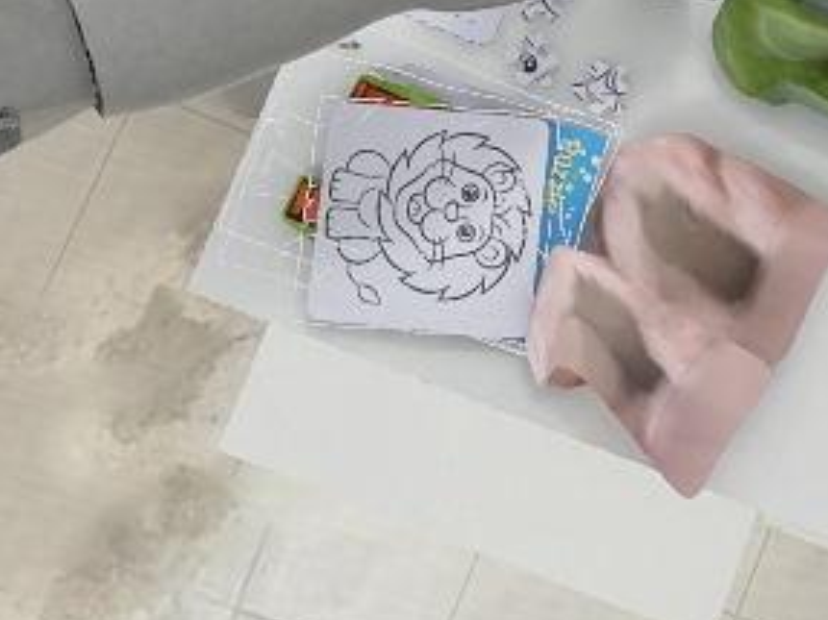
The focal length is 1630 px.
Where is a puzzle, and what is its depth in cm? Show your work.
Position in the image: (393, 200)
Edge pixels: (303, 207), (550, 231)
Size in pixels = sqrt((550 - 303)^2 + (231 - 207)^2) = 248 px
Real size: about 15.2 cm
Depth = focal length * real size / size in pixels = 1630 * 15.2 / 248 = 99.9 cm
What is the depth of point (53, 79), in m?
0.675
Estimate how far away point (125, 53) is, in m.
0.681
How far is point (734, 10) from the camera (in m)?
0.984
